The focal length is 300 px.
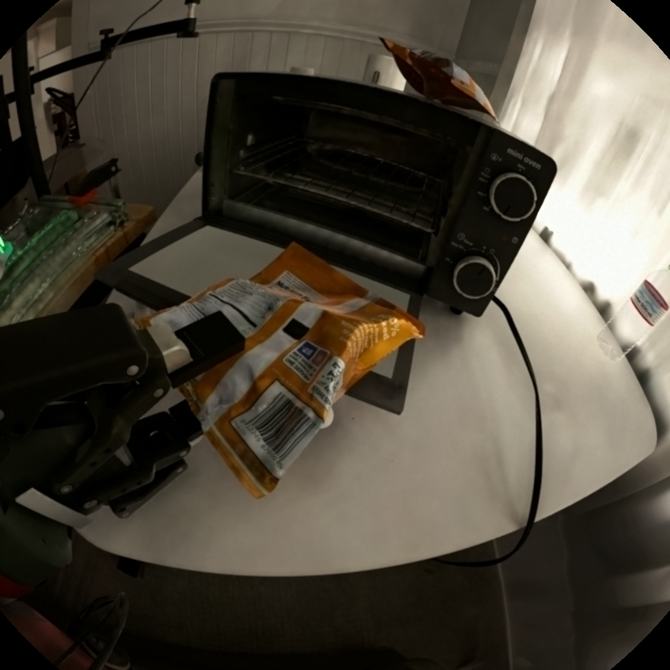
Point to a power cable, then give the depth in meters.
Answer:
(504, 558), 0.195 meters

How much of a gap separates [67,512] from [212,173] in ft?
1.16

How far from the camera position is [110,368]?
0.07m

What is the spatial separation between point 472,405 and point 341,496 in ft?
0.48

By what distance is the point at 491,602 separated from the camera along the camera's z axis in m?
0.62

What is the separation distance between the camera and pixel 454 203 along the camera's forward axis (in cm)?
24.9

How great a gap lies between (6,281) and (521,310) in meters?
0.69

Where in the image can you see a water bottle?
(610, 335)

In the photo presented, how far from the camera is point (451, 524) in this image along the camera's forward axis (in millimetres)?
181

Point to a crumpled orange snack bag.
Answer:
(435, 75)

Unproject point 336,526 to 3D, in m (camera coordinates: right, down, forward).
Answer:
(0.001, 0.129, 0.173)

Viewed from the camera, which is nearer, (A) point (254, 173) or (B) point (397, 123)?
(B) point (397, 123)

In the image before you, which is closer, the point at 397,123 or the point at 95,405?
the point at 95,405

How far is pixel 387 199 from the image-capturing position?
357 millimetres

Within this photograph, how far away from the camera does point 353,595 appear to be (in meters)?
0.64

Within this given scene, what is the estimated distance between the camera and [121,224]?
0.33 metres

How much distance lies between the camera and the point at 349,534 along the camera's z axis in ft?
0.56

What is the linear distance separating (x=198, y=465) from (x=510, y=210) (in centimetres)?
31.8

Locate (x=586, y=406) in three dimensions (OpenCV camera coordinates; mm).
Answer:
(317, 90, 275)

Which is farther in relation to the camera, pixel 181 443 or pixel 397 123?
pixel 397 123
